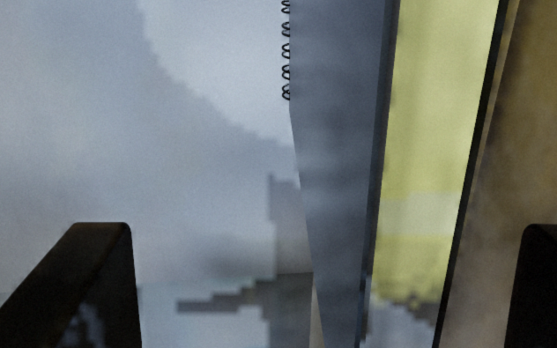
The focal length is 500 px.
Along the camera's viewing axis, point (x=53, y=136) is 4.6 ft out.
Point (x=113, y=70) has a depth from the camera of 4.4 ft.
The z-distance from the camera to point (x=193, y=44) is 4.3 ft.
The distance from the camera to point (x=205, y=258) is 5.5 ft.
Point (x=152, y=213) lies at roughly 5.1 ft from the camera.
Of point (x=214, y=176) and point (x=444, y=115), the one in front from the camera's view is point (x=444, y=115).
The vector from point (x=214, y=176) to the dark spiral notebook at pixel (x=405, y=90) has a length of 4.9 ft.
